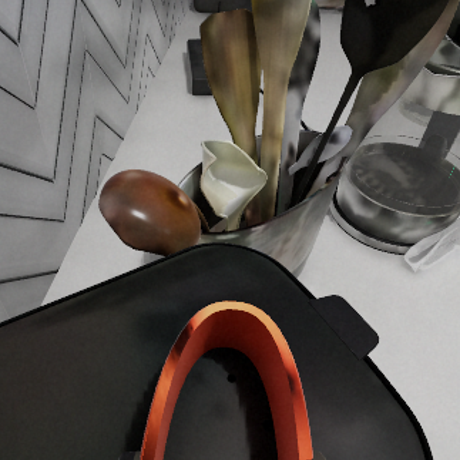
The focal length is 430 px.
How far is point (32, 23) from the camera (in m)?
0.39
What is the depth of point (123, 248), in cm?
55.5
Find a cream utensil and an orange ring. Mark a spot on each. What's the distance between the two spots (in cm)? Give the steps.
Cream utensil: at (222, 177), depth ~ 40.4 cm
Orange ring: at (282, 380), depth ~ 13.2 cm
Offset in the image plane ~ 10.7 cm
Depth offset = 40.4 - 13.2 = 27.2 cm
Straight-line distance = sqrt(offset in the image plane**2 + depth offset**2) = sqrt(10.7**2 + 27.2**2) = 29.2 cm
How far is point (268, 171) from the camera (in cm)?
42.1
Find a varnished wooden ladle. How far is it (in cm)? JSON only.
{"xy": [145, 197], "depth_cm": 26.3}
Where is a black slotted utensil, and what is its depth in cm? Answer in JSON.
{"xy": [393, 10], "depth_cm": 34.8}
